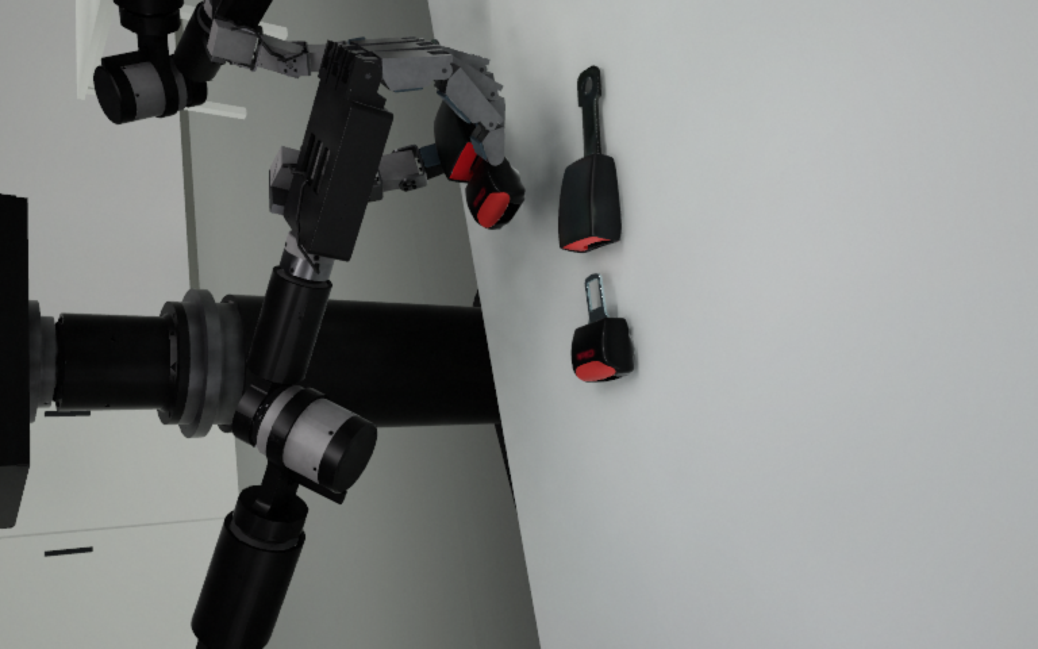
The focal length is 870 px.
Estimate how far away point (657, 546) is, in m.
0.67
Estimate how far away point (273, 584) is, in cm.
75.7
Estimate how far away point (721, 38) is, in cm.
63.4
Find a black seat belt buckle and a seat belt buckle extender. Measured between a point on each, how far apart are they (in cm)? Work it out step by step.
Black seat belt buckle: at (598, 192), depth: about 70.8 cm
Seat belt buckle extender: at (608, 344), depth: about 68.9 cm
Difference in the image plane: about 12.3 cm
Depth difference = 70.8 - 68.9 = 1.9 cm
Total distance = sqrt(difference in the image plane^2 + depth difference^2) = sqrt(12.3^2 + 1.9^2) = 12.4 cm
